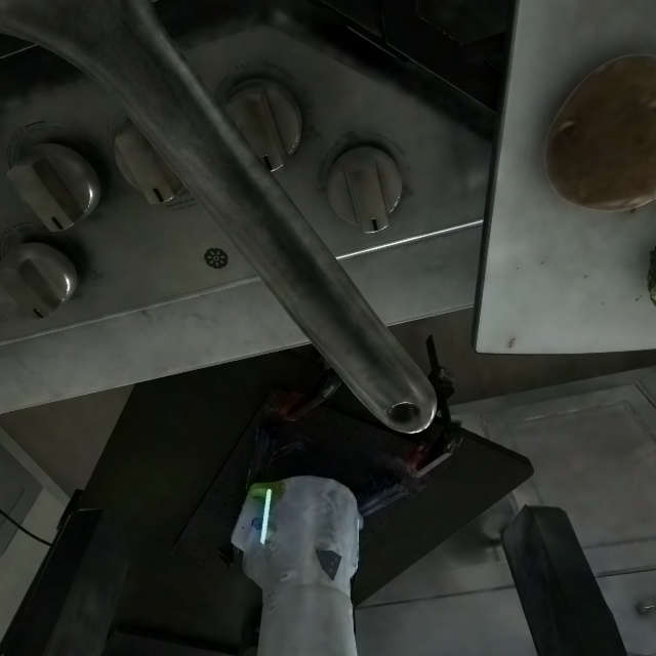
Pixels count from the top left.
what is distance of the stove knob at pixel (x=79, y=190) to the camera
[cm]
Answer: 25.6
what is distance of the hob grate at pixel (x=480, y=75) to the camera
[cm]
Answer: 21.7
what is distance of the point at (x=588, y=633) to the camera
[cm]
Answer: 7.3
what is distance of the point at (x=415, y=105) to the camera
[cm]
Answer: 25.4
